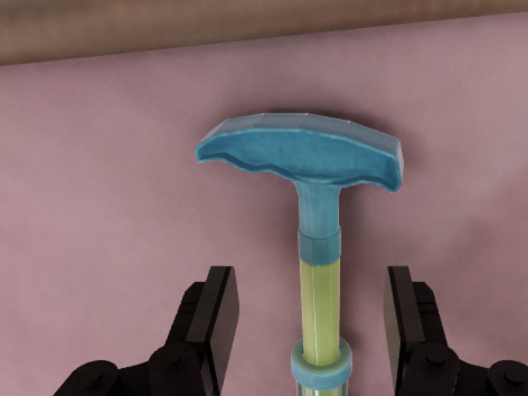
Operator: How far forward until the jaws are level with the spot at pixel (x=122, y=355)?
Robot: 0.062 m.
Operator: In the approach direction, what's the distance between the fingertips and the spot at pixel (x=505, y=8)?
Robot: 0.042 m.
Operator: In the left-right direction, how far is the spot at pixel (x=509, y=147) from the fingers?
Robot: Right by 0.078 m.
Operator: How far is the spot at pixel (x=122, y=355) displaced sideways from the gripper fingers?
Robot: Left by 0.103 m.
Operator: Am I to the right of the spot at pixel (x=505, y=8), meaning I should slide left? Reply YES or NO.
Robot: NO.
